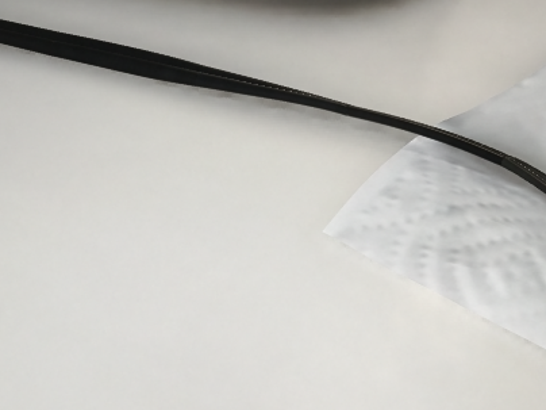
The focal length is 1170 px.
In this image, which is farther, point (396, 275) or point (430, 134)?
point (430, 134)

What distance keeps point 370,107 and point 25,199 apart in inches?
3.75

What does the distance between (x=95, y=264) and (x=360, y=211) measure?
0.062m

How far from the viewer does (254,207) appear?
0.905 feet

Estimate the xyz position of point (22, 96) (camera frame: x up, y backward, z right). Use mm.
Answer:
(29, -316, -66)

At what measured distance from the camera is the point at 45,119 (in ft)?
1.007

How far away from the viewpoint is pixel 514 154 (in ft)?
0.959

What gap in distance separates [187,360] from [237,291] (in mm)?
24

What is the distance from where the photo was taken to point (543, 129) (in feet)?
0.986

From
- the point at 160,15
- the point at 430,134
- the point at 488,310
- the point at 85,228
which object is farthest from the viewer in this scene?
the point at 160,15

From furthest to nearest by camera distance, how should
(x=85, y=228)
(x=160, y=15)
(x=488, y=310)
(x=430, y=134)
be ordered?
(x=160, y=15), (x=430, y=134), (x=85, y=228), (x=488, y=310)

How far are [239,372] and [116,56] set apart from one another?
125mm

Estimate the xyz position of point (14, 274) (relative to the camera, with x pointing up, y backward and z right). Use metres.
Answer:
(-0.015, -0.255, -0.056)

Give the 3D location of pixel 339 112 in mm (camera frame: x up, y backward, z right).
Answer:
(24, -300, 17)

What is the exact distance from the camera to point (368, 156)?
11.60 inches

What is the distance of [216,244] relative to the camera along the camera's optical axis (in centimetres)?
26.4

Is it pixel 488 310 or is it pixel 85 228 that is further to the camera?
pixel 85 228

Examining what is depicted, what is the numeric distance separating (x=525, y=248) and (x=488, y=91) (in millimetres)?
76

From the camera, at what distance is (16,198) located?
278mm

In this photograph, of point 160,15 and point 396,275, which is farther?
point 160,15

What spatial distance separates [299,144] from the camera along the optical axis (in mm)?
299

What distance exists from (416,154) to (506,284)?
0.054m

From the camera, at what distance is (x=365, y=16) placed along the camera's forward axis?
14.10 inches
